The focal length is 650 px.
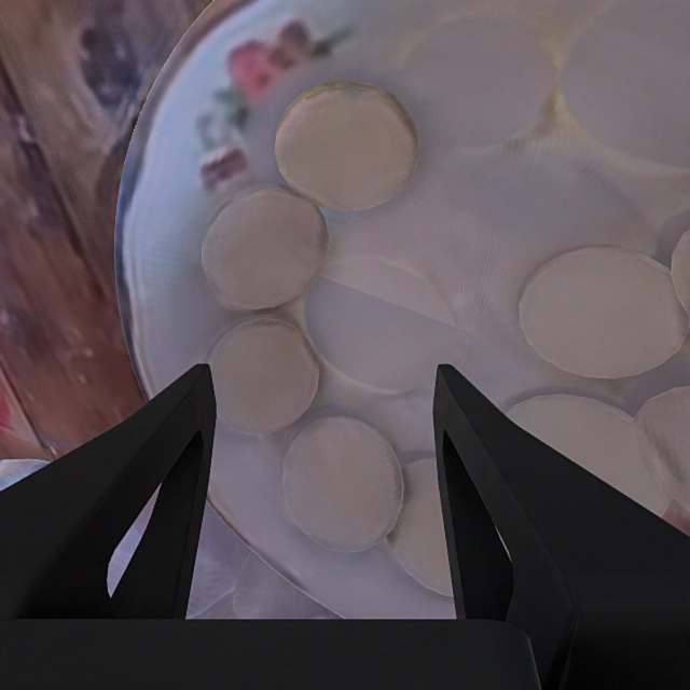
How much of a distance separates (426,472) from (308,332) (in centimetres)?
6.3

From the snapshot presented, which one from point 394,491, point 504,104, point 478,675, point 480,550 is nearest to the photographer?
point 478,675

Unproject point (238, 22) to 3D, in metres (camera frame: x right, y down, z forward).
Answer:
(-0.026, -0.079, 0.158)

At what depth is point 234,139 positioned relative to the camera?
179mm

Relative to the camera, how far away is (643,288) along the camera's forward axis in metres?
0.170

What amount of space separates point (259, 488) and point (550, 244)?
130mm

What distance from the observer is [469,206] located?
18.5cm

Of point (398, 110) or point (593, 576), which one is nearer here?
point (593, 576)

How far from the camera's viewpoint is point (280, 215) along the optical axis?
0.193 m

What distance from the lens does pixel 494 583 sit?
0.389ft

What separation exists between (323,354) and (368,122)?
0.087 meters

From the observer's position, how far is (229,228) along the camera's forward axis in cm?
19.1

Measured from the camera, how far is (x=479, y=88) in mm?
162

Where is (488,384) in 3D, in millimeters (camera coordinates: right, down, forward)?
(46, 13, 207)

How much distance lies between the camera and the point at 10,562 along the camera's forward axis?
70 mm

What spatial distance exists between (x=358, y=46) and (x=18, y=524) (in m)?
0.129

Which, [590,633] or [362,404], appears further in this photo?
[362,404]

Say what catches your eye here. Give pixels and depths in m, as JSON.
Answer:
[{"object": "round disc", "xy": [331, 153], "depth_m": 0.177}]
